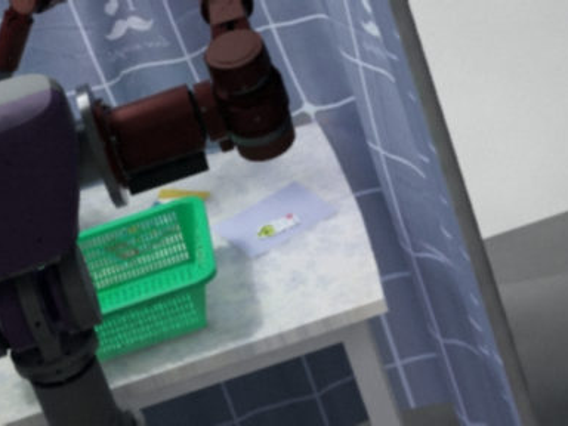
1. Give the depth of the white sticker seen at 281,224 relative to the camera.
(A) 66.8 ft
(B) 14.4 ft
(C) 143.9 ft
(D) 31.0 ft
(B) 14.4 ft
2. Find the distance between the green plastic bin seen at 148,317 and the camera.
(A) 14.0 ft
(B) 30.4 ft
(C) 66.0 ft
(D) 6.5 ft
(A) 14.0 ft
3. Depth of the lavender sheet seen at 230,228 from the viewer?
(A) 59.8 ft
(B) 7.2 ft
(C) 14.5 ft
(D) 29.5 ft
(C) 14.5 ft
4. Estimate depth: the point at 48,414.
(A) 13.1 ft
(B) 74.6 ft
(C) 41.8 ft
(D) 23.4 ft
(A) 13.1 ft
5. please estimate depth for the point at 110,394
(A) 100.0 ft
(B) 25.9 ft
(C) 13.2 ft
(D) 50.9 ft
(C) 13.2 ft
6. Determine whether the point at 219,391 is positioned at a distance of less than 22 ft from the camera.
(A) Yes
(B) No
(A) Yes
7. Compare the depth of the point at 289,55 and the point at 441,193. Which is farther?
(A) the point at 441,193
(B) the point at 289,55
(B) the point at 289,55
